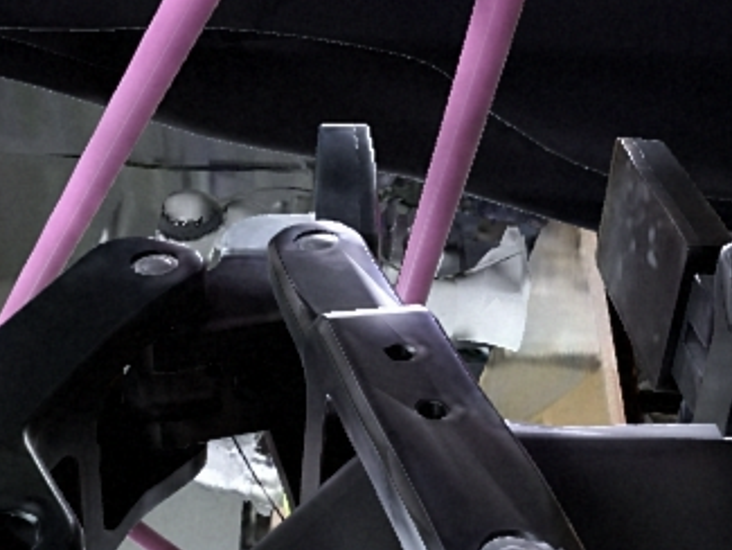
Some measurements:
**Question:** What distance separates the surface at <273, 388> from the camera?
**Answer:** Approximately 132 mm.

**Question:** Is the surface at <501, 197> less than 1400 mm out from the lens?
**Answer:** yes

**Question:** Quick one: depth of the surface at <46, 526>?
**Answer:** Roughly 87 mm from the viewpoint.

